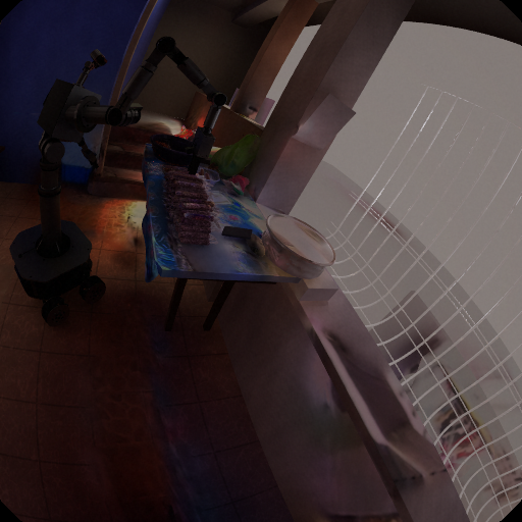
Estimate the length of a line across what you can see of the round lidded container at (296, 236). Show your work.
Actual span ≈ 32.6 cm
Opposite edges: (267, 217), (334, 261)
Span in pixels = √((334 - 267)² + (261 - 217)²) = 80 px
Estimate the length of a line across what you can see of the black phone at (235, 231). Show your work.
Actual span ≈ 11.7 cm
Opposite edges: (222, 230), (251, 234)
Span in pixels = √((251 - 222)² + (234 - 230)²) = 29 px
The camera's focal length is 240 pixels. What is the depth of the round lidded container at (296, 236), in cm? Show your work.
Depth = focal length × actual span / span in pixels = 240 × 32.6 / 80 = 97.8 cm
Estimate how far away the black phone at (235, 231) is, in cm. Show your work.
Depth = focal length × actual span / span in pixels = 240 × 11.7 / 29 = 96.8 cm
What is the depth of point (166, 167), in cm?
112.4
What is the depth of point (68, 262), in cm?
111.6
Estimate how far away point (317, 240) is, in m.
1.01
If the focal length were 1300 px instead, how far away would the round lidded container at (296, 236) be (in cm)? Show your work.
Depth = focal length × actual span / span in pixels = 1300 × 32.6 / 80 = 529.8 cm
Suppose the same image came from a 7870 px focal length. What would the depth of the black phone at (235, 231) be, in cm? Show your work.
Depth = focal length × actual span / span in pixels = 7870 × 11.7 / 29 = 3175.1 cm
